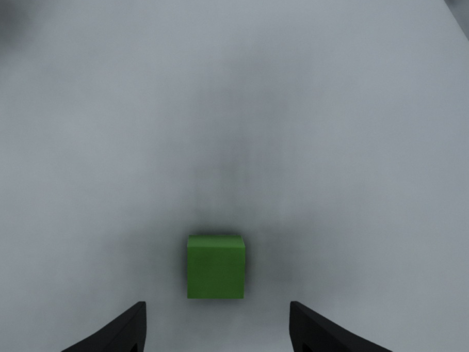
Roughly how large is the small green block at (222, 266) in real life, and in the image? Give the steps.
Real size ~ 2.9 cm
Opposite edges: (187, 266), (244, 266)
Apparent size = 244 - 187 = 57 px
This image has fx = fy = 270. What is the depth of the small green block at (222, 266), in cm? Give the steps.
Distance from the camera = focal length * real size / apparent size = 270 * 2.9 / 57 = 13.7 cm
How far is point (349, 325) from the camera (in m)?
0.16
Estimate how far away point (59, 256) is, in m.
0.15
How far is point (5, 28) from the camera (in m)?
0.14
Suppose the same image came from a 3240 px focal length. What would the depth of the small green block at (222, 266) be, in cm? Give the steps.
Distance from the camera = focal length * real size / apparent size = 3240 * 2.9 / 57 = 164.8 cm
